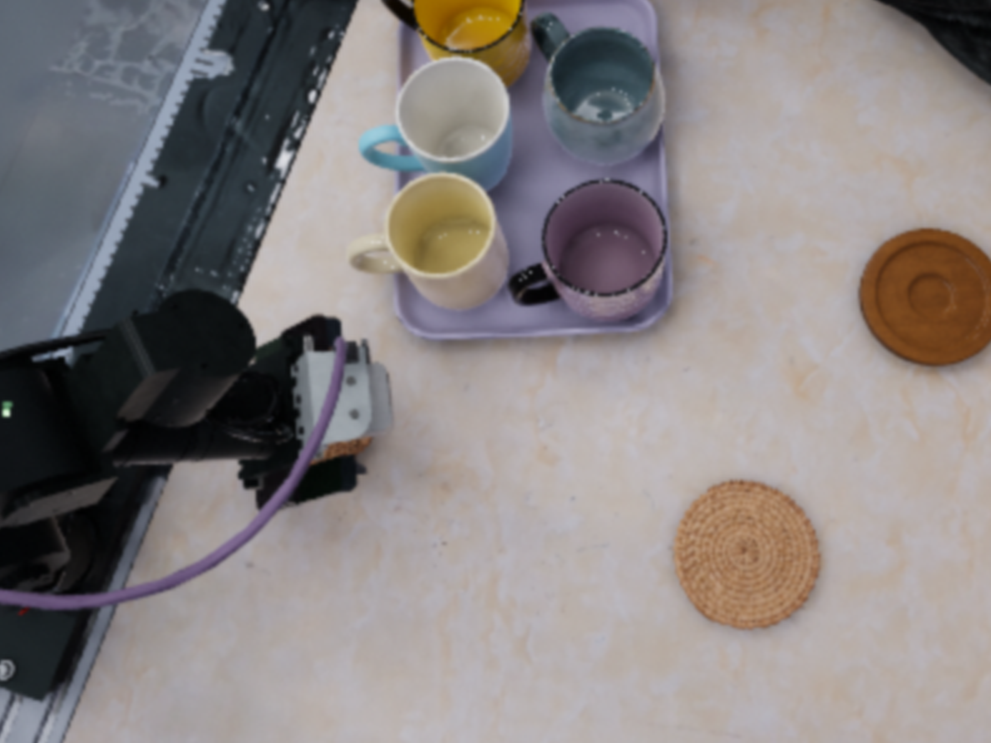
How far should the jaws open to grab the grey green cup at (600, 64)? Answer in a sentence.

My estimate is 88 millimetres.

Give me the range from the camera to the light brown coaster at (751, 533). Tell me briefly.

771 millimetres.

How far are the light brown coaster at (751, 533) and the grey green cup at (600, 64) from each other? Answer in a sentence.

It's about 395 millimetres.

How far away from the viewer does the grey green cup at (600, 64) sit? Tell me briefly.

856 millimetres, roughly.

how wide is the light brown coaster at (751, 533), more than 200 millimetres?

No.

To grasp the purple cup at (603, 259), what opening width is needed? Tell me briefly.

Somewhere near 93 millimetres.

